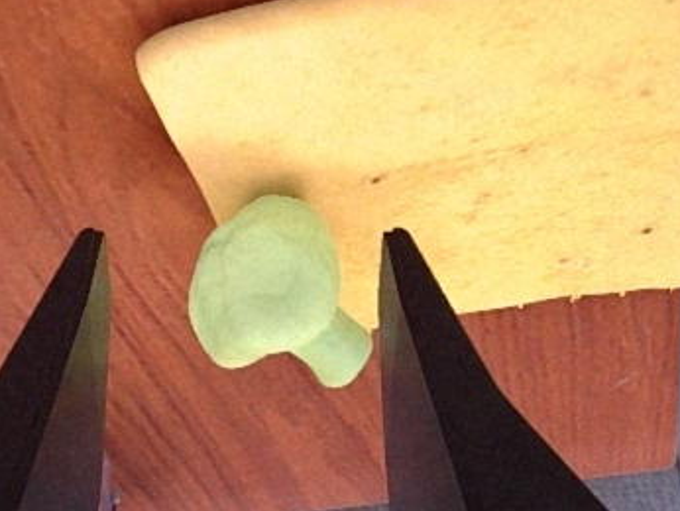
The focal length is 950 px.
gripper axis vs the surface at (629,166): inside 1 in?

No

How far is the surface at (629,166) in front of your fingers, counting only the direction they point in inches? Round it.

3 in

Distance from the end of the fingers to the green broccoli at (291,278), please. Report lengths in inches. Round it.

2 in

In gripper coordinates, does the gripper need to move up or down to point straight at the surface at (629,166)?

Down

